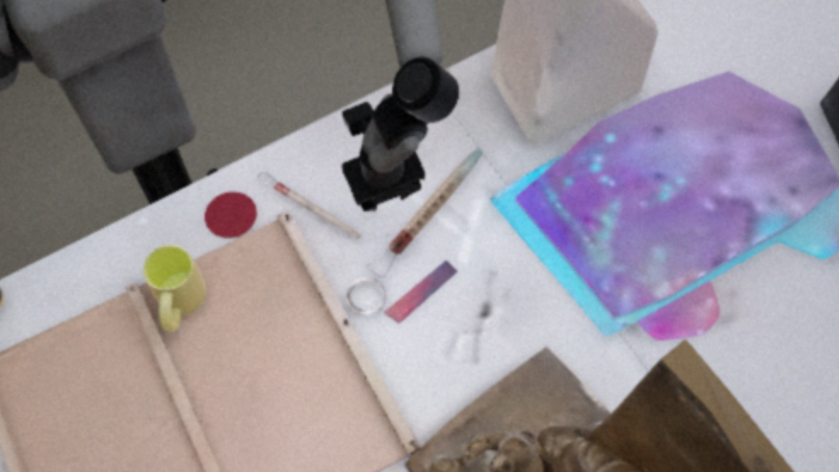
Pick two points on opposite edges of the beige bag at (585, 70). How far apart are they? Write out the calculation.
Actual span ≈ 24.9 cm
Endpoints: (491, 70), (647, 70)
Span in pixels = 647 − 491 = 156 px
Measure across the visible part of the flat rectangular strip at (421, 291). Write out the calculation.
Actual span ≈ 13.1 cm
Endpoints: (391, 318), (452, 265)
Span in pixels = √((452 − 391)² + (318 − 265)²) = 81 px
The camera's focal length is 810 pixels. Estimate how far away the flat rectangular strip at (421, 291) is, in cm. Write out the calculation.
Depth = focal length × actual span ÷ span in pixels = 810 × 13.1 ÷ 81 = 131.0 cm
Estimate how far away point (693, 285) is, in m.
1.239
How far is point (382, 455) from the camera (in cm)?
118.7
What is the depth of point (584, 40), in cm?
115.8
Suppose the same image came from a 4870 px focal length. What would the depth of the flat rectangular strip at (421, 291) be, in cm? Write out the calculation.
Depth = focal length × actual span ÷ span in pixels = 4870 × 13.1 ÷ 81 = 787.6 cm
